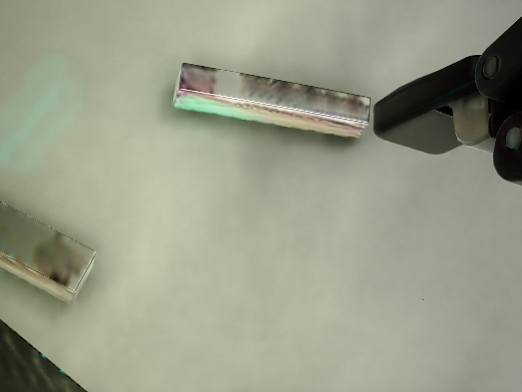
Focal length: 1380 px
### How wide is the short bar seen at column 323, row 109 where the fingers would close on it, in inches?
0.6 inches or so.

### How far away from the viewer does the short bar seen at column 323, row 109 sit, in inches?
The short bar seen at column 323, row 109 sits about 15.8 inches away.

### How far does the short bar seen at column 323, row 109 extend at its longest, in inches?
Estimated 2.3 inches.

